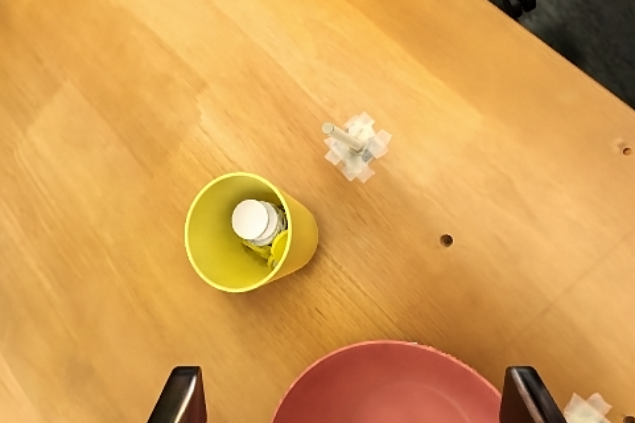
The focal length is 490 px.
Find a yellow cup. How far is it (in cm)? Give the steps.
Pixel: (215, 213)
Edge pixels: (187, 255), (300, 204)
Apparent size = sqrt((300 - 187)^2 + (255 - 204)^2) = 124 px
Physical size ≈ 8.3 cm
Distance = focal length * physical size / apparent size = 490 * 8.3 / 124 = 32.8 cm
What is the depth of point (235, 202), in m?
0.36
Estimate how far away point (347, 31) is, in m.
0.40
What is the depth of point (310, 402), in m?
0.34
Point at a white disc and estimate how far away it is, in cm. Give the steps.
Pixel: (254, 226)
Edge pixels: (250, 199), (250, 239)
Apparent size = 239 - 199 = 40 px
Physical size ≈ 2.8 cm
Distance = focal length * physical size / apparent size = 490 * 2.8 / 40 = 34.3 cm
